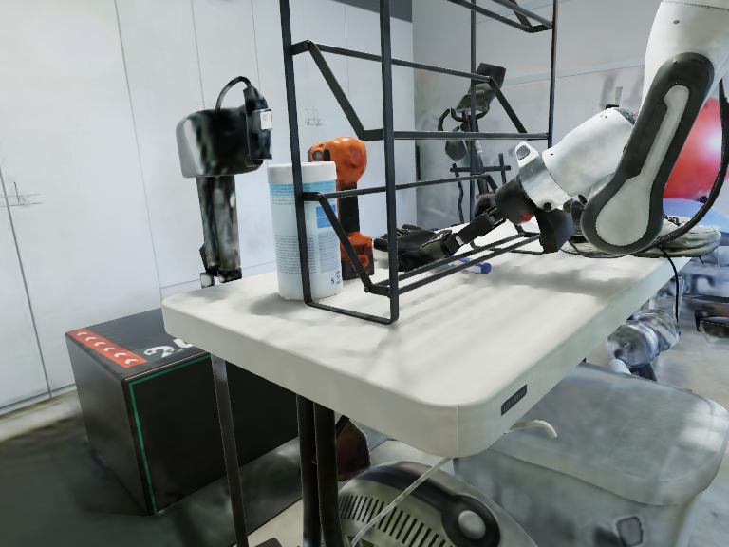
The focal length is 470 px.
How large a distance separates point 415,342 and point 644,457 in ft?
1.523

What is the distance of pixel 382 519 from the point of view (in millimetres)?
715

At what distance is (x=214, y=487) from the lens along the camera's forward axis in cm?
160.7

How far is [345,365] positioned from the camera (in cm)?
50.4

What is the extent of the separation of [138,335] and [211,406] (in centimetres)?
40.9

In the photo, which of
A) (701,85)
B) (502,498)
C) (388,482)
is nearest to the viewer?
(701,85)

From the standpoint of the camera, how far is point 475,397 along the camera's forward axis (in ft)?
1.383

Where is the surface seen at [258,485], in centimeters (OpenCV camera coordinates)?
(-36.1, 72.4, 160.6)

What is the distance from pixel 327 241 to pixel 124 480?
1.388 metres

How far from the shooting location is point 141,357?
1.527 m

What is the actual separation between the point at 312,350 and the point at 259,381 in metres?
1.251

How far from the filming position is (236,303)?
0.757 meters

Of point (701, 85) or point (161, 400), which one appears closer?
point (701, 85)

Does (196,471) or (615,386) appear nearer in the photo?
(615,386)

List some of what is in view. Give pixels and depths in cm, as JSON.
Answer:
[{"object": "black wire rack", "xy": [297, 47], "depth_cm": 63.5}]

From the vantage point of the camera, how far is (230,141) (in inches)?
32.57

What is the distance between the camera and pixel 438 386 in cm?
44.5

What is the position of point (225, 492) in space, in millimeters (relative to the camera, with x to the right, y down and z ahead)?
(-467, 735, 1581)
